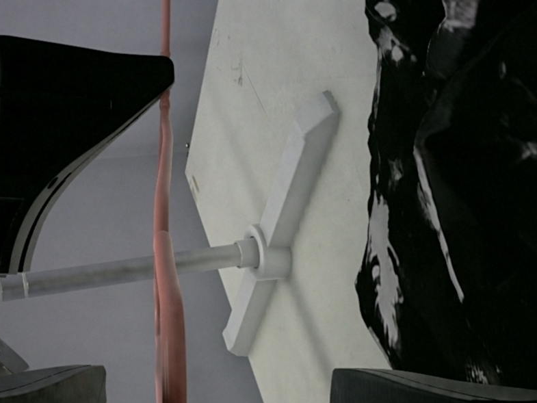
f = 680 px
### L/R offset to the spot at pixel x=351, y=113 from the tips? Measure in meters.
0.11 meters right, roughly.

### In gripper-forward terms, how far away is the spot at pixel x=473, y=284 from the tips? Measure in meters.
Approximately 0.16 meters.

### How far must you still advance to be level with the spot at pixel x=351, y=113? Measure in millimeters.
Estimated 394 millimeters.

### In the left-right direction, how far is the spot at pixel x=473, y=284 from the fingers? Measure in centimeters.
13 centimeters right, approximately.

